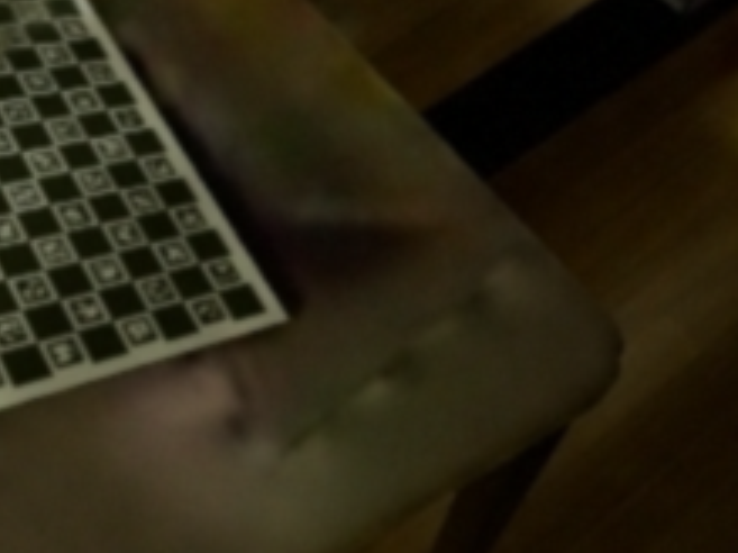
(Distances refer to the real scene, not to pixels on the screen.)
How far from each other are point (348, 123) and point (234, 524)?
9.60 inches

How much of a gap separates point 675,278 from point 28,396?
824 mm

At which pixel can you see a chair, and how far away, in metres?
(271, 470), 0.480 metres

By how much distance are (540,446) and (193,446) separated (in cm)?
22.6

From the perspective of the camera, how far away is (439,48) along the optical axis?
125.7cm

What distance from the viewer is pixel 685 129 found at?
1213mm

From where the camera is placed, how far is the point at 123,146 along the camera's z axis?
0.56 meters

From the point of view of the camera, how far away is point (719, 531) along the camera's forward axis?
0.97 meters

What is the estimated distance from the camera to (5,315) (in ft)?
1.52

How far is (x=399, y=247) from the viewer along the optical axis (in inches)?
21.61

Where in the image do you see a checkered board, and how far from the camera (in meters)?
(28,146), 0.533 meters

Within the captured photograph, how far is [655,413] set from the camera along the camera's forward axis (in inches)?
40.52

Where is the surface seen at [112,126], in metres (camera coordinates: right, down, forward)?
(-0.144, -0.083, 0.564)

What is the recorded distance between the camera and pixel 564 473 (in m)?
0.99

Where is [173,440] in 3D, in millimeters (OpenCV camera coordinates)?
(-96, 80, 485)
